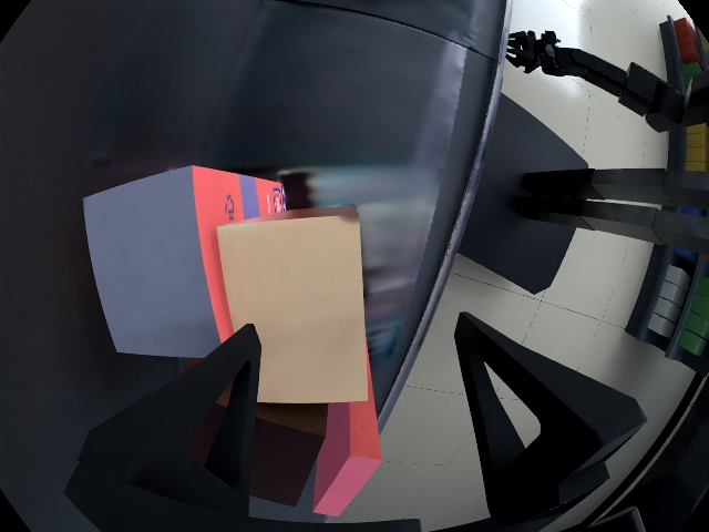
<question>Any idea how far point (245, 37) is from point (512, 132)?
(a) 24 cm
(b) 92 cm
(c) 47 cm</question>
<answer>b</answer>
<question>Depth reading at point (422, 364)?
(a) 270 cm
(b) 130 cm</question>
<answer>b</answer>
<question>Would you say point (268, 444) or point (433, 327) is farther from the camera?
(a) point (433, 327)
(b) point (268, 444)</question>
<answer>a</answer>
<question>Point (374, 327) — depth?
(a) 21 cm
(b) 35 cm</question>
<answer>b</answer>
